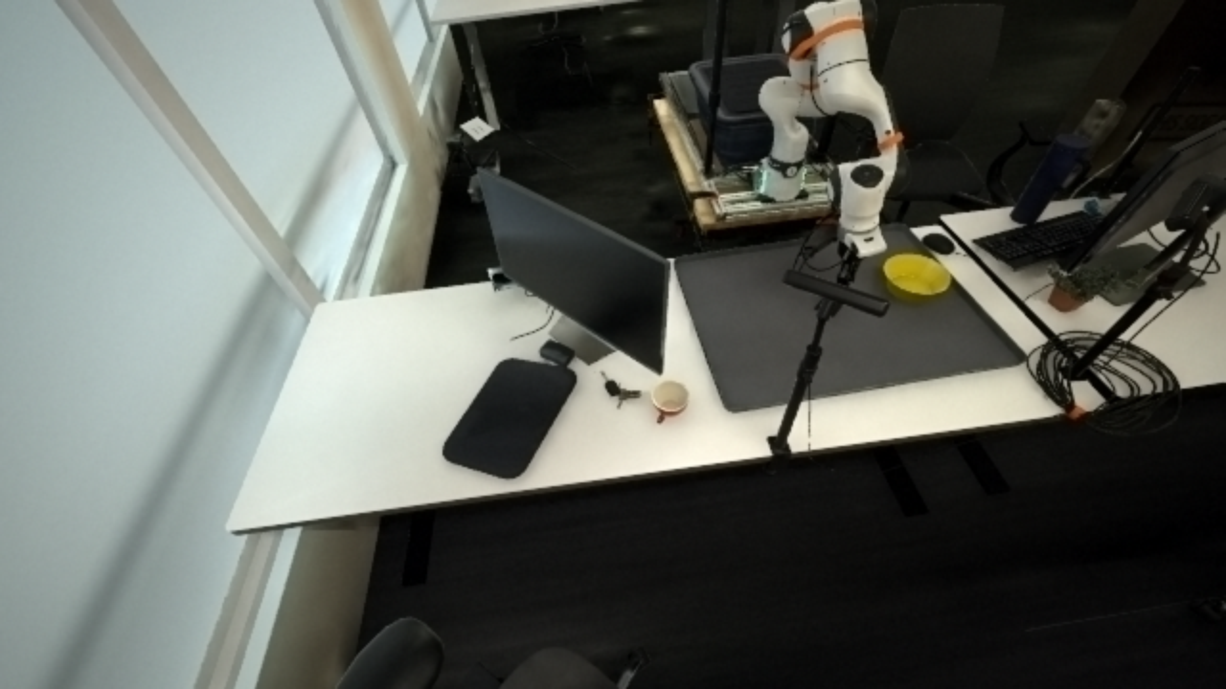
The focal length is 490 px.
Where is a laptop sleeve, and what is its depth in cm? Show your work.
Pixel: (516, 416)
Edge pixels: (477, 470), (540, 363)
Apparent size = √((540 − 477)² + (470 − 363)²) = 124 px
Physical size ≈ 33.8 cm
Distance = focal length × physical size ÷ apparent size = 490 × 33.8 ÷ 124 = 133.6 cm
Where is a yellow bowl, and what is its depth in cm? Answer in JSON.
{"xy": [901, 270], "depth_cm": 151.5}
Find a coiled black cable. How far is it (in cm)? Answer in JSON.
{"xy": [1075, 410], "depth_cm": 115.6}
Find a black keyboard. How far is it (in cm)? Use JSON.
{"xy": [1002, 247], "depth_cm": 152.3}
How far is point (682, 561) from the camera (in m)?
1.73
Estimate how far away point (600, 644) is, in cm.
157.8
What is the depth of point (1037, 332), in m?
1.35
